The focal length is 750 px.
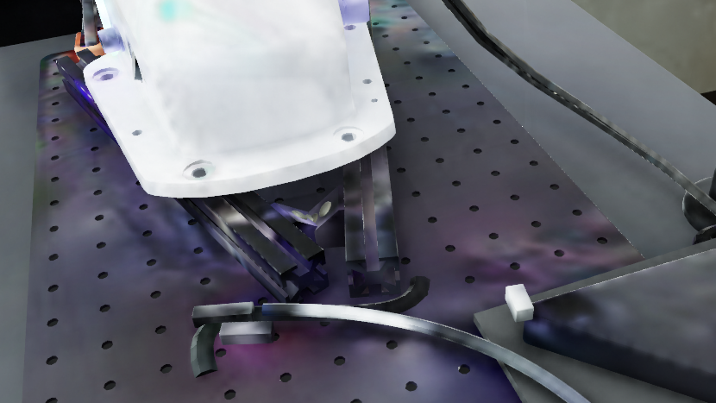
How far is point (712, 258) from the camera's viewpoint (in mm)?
339

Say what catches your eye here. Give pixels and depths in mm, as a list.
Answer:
- dark rectangular slab [664, 324]: 311 mm

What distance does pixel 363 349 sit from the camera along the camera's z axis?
348 millimetres

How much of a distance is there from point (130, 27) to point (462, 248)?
0.680 feet

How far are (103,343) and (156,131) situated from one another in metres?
0.119

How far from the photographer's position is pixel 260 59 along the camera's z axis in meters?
0.371

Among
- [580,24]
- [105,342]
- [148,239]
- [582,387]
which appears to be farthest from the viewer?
[580,24]

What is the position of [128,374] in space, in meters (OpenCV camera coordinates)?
(-0.105, 0.079, 0.349)

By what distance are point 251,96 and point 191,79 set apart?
0.030 metres

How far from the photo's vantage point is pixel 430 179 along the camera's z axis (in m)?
0.445

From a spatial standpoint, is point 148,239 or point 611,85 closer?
point 148,239

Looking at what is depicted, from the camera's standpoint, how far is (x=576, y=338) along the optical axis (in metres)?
0.317

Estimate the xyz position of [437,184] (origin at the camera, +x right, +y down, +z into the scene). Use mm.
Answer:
(47, -10, 440)

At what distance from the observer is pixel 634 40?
1745 millimetres

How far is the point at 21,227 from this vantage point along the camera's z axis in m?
0.455

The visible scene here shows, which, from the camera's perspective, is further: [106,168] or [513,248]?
[106,168]

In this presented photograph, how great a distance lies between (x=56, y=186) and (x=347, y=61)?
205mm

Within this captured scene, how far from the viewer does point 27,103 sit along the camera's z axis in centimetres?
57.1
